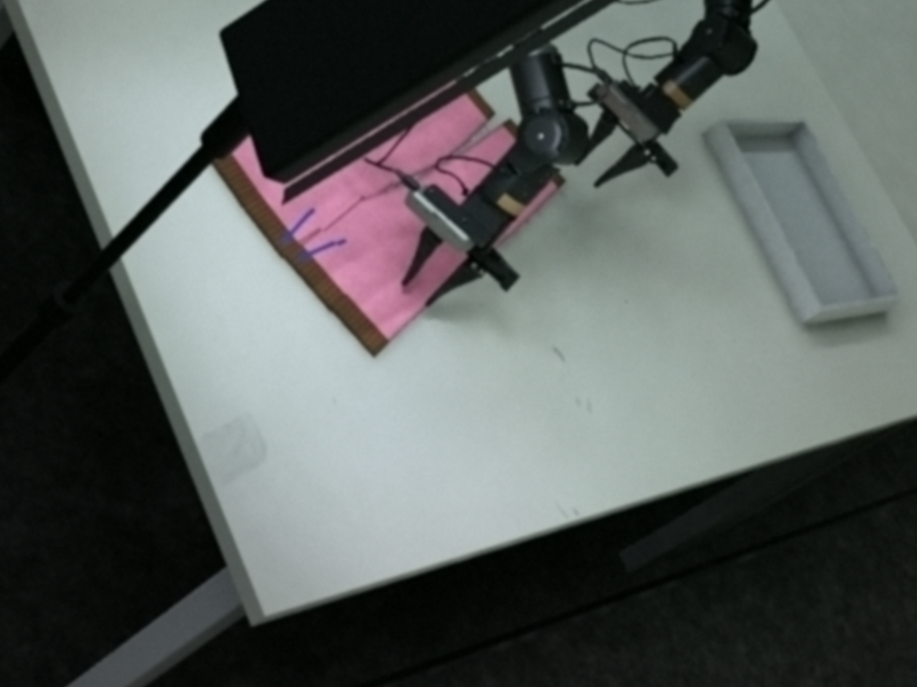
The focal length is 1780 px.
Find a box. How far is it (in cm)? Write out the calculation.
Pixel: (776, 171)
Opposite edges: (747, 119), (854, 316)
Apparent size = √((854 − 747)² + (316 − 119)²) = 224 px
True size ≈ 31.4 cm
Depth = focal length × true size ÷ apparent size = 1780 × 31.4 ÷ 224 = 249.5 cm
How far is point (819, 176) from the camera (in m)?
2.60
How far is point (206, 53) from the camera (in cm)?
198.9
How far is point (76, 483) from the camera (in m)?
2.48
